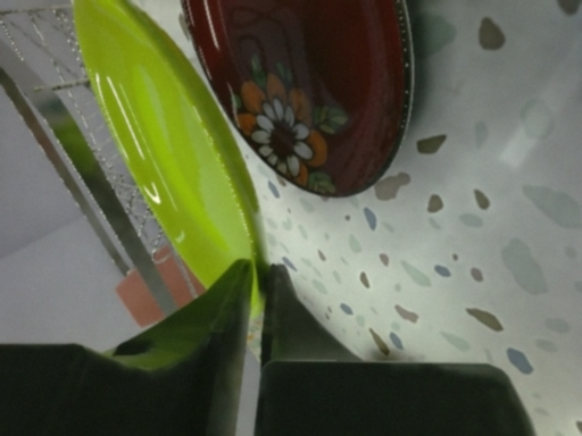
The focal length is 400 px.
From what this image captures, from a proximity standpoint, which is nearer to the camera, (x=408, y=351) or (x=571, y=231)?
(x=571, y=231)

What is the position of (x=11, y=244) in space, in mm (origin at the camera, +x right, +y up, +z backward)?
(-467, -45, -677)

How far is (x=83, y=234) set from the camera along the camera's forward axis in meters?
0.719

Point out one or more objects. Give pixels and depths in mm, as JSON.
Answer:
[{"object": "dish rack", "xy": [81, 157], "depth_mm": 246}]

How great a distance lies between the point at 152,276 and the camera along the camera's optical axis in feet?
1.082

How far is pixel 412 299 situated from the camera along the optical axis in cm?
24.8

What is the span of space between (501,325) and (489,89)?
118 mm

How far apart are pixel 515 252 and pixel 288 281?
0.105 metres

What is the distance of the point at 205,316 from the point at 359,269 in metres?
0.200

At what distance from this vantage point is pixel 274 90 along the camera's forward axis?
9.01 inches

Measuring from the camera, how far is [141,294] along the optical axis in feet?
1.358

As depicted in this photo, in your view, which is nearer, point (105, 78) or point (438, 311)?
point (105, 78)

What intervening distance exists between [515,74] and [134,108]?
0.176 m

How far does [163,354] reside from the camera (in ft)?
0.215

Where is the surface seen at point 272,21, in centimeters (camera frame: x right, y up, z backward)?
(-0.9, 9.6, -19.7)

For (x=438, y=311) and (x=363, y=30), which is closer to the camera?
(x=363, y=30)

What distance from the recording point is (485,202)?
0.547 feet

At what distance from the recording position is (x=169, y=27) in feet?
1.014
